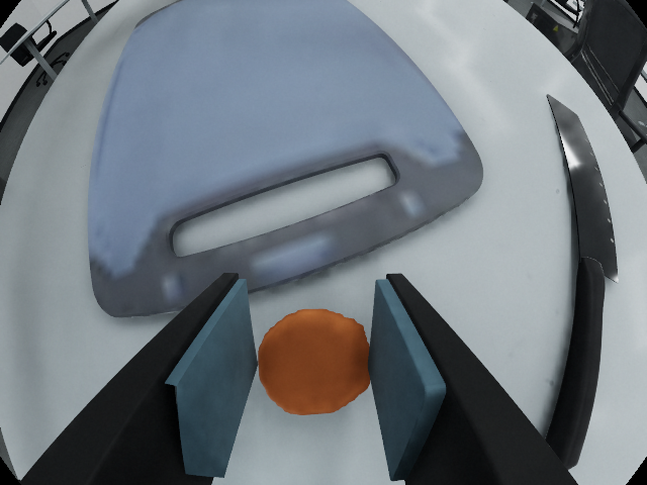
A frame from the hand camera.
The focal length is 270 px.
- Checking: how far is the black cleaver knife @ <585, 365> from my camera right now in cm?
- 8.2 centimetres, roughly.
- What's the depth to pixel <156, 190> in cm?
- Its depth is about 12.2 centimetres.
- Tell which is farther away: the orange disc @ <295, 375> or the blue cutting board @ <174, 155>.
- Farther: the blue cutting board
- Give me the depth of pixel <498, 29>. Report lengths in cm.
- That's 20.3 centimetres.
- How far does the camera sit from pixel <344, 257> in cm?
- About 11.2 centimetres.
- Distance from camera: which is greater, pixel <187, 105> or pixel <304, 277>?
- Pixel <187, 105> sits farther back.
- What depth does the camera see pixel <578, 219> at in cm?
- It's about 11.8 centimetres away.
